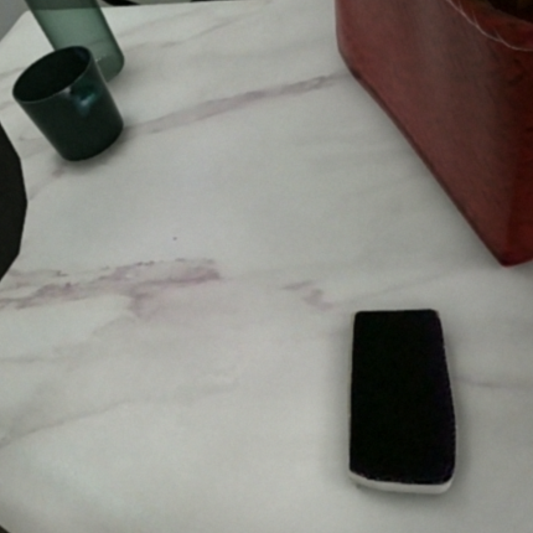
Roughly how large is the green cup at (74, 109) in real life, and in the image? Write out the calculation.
Actual size: about 12.2 cm
Endpoints: (40, 57), (103, 151)
Apparent size = sqrt((103 - 40)^2 + (151 - 57)^2) = 113 px
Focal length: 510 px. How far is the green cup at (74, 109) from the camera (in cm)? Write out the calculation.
Depth = focal length * actual size / apparent size = 510 * 12.2 / 113 = 55.1 cm
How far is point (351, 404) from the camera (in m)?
0.31
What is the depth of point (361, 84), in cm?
49.9
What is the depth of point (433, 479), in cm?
27.4
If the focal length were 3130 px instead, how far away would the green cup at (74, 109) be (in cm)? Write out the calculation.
Depth = focal length * actual size / apparent size = 3130 * 12.2 / 113 = 337.9 cm
